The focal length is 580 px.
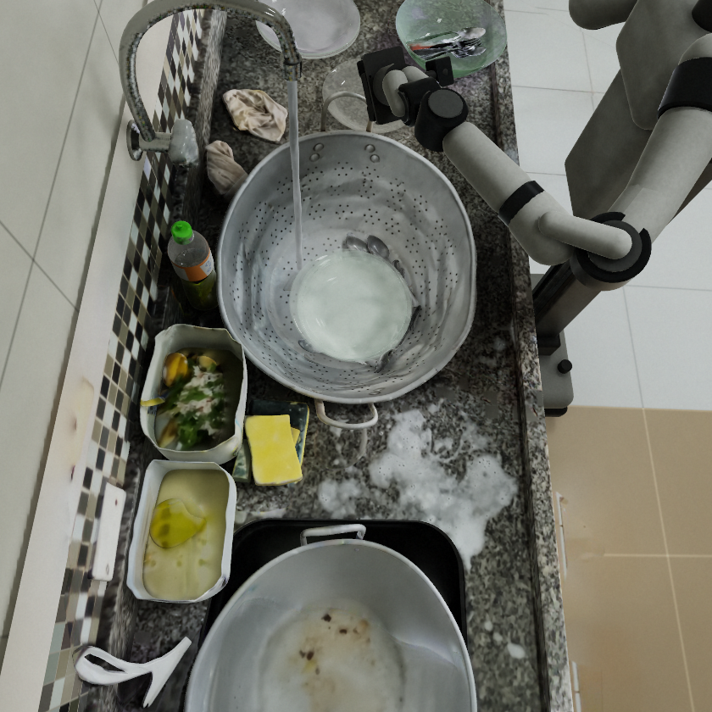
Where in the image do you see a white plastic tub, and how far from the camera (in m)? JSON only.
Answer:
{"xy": [203, 562], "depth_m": 0.856}

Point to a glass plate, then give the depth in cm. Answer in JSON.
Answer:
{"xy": [337, 324], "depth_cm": 112.2}

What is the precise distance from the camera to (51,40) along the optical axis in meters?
0.579

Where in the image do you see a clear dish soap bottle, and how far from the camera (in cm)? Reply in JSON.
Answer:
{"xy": [191, 258], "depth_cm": 87.0}

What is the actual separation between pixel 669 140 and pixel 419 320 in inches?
22.47

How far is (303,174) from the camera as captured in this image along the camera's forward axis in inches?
43.38

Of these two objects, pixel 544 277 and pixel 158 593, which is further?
pixel 544 277

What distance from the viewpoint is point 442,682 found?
36.35 inches

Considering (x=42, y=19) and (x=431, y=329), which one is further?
(x=431, y=329)

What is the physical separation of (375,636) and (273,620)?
0.179 m

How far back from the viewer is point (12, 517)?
55.5 centimetres

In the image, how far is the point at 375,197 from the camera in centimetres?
116.5

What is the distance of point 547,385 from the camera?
1.807 metres

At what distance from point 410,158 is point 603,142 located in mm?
348

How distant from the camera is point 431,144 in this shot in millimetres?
781

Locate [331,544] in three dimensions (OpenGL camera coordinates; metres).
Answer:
(-0.037, -0.294, -0.917)

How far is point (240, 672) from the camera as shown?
971mm

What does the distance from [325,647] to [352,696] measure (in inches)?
3.46

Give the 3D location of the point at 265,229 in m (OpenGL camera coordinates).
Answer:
(-0.170, 0.241, -1.109)

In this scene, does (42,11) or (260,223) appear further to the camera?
(260,223)
